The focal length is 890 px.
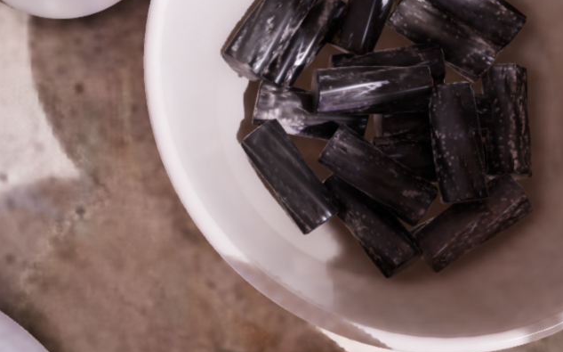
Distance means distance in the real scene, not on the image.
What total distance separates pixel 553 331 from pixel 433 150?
7.8 centimetres

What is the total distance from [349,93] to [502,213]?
62mm

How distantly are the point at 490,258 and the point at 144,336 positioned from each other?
118 millimetres

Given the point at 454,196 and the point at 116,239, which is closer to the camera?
the point at 454,196

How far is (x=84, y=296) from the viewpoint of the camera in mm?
304

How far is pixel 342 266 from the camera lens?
293 mm

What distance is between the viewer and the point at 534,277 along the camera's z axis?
268 mm

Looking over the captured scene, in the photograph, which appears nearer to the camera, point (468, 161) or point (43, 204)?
point (468, 161)

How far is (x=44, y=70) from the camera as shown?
0.31 meters

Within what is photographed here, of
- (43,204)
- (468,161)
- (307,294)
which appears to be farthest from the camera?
(43,204)

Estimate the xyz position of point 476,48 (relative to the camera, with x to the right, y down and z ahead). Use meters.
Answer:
(0.066, -0.043, 0.305)

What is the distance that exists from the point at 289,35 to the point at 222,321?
10.0cm

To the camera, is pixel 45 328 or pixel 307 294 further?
pixel 45 328

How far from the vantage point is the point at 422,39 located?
30.8 cm

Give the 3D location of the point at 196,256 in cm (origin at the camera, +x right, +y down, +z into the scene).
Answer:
(-3.0, 2.8, 30.9)

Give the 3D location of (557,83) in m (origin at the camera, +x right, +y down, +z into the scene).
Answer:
(0.093, -0.031, 0.306)

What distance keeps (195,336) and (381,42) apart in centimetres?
12.2

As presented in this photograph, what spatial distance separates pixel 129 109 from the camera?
1.027 ft

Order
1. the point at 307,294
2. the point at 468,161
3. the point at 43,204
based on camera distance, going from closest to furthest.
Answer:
the point at 307,294 < the point at 468,161 < the point at 43,204

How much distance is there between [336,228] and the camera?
1.002 feet

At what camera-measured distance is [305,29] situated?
0.30 m

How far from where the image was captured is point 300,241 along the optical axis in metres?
0.29

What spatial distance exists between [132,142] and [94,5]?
1.94 inches
